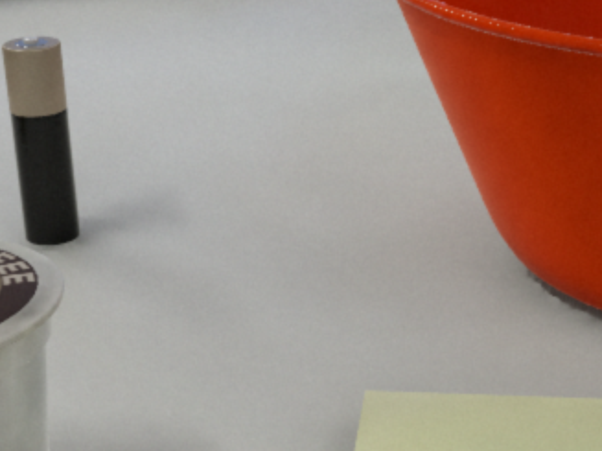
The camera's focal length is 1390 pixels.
Camera distance of the small cylinder at (32,124)? Give it in cm. Answer in JSON.
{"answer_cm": 33.1}
Compute the depth of the spot at (509,242) in camera coordinates. Give it in cm. Answer in JSON.
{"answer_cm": 31.1}
Say the depth of the spot at (400,426). Give it in cm. Answer in JSON.
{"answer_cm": 23.1}
What's the camera's distance to the spot at (577,240)? Give it in cm. Answer in JSON.
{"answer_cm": 28.0}
Distance, the spot at (400,426) to the small cylinder at (32,124)? Give it in cm. Answer in JSON.
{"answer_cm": 14.0}
The spot at (323,70) and the spot at (435,8): which one is nearer to the camera? Answer in JSON.
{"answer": "spot at (435,8)"}
